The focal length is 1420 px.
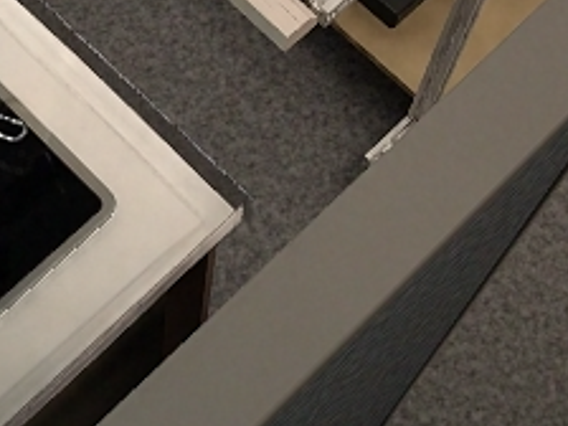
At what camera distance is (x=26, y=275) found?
79.7cm

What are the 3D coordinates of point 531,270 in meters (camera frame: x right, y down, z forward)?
(0.262, 0.060, 1.521)

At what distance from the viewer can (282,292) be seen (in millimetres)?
546

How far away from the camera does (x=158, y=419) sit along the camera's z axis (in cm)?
52.4

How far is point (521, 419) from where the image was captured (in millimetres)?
1462

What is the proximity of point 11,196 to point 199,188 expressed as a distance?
0.109 meters

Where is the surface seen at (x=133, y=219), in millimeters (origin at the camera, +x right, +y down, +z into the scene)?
(-87, 4, 819)

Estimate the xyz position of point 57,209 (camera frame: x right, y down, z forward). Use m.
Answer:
(-0.131, -0.002, 0.813)

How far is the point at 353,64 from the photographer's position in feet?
5.212

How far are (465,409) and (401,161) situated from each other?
92.6 centimetres

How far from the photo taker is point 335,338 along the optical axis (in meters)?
0.542

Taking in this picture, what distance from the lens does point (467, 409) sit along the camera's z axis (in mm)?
1460

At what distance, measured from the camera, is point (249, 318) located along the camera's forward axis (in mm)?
541

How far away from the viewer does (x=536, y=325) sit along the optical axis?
1.499 m
